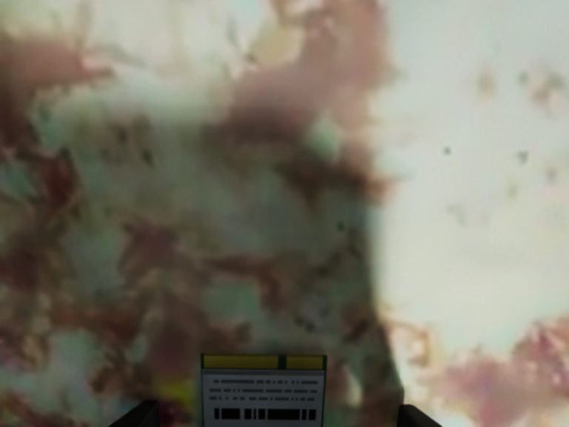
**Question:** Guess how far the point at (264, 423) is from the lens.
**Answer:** About 10.7 centimetres.

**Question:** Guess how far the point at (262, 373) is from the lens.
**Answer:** About 10.4 centimetres.

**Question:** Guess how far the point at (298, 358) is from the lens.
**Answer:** About 10.4 centimetres.

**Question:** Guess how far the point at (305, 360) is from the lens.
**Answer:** About 10.4 centimetres.

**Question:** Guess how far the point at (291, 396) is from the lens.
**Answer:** About 10.5 centimetres.

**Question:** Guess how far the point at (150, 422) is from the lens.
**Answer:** About 9.8 centimetres.

